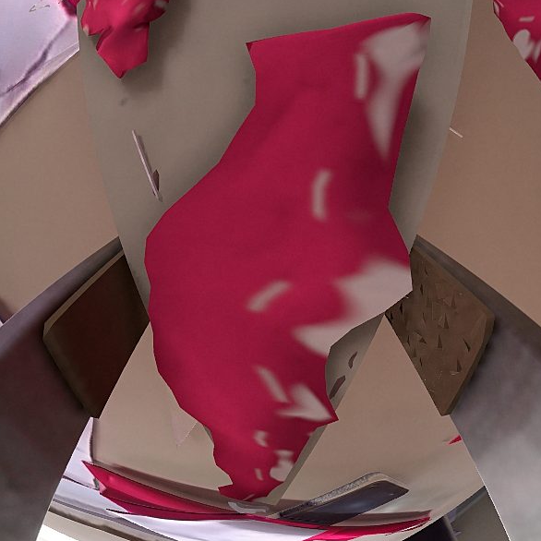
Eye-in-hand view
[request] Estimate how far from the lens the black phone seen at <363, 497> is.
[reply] 22.1cm.
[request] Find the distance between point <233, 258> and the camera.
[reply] 5.7cm.
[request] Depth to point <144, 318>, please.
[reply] 8.0cm.
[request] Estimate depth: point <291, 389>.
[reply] 7.2cm.
